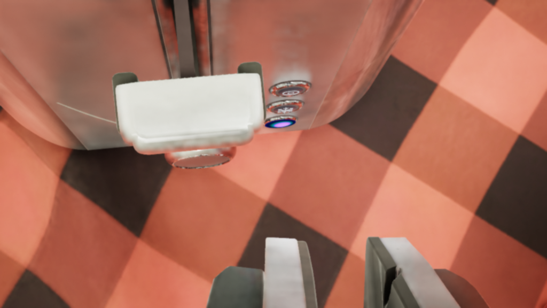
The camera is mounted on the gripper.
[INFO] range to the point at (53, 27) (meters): 0.139
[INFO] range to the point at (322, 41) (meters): 0.164
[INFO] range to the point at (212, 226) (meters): 0.268
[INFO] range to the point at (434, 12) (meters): 0.280
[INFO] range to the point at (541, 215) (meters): 0.280
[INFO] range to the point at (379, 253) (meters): 0.094
